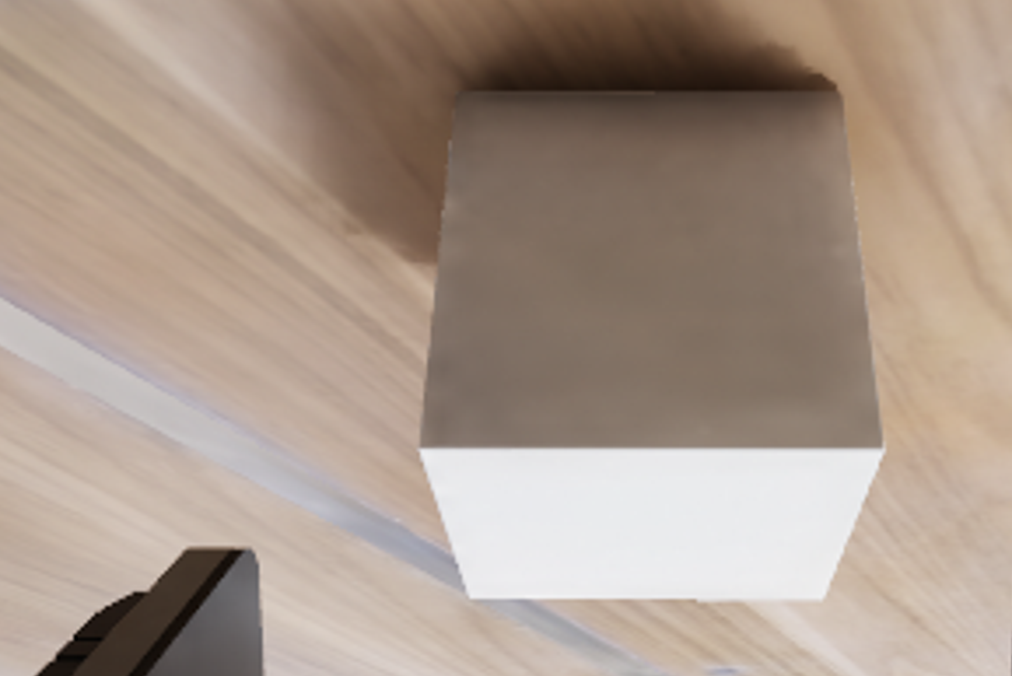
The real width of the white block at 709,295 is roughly 6.4 centimetres.
